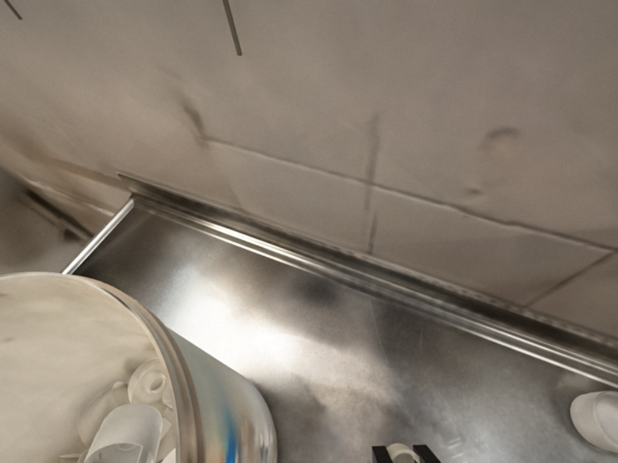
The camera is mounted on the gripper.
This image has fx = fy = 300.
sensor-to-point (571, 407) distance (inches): 13.0
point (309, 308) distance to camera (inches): 16.5
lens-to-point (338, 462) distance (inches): 12.8
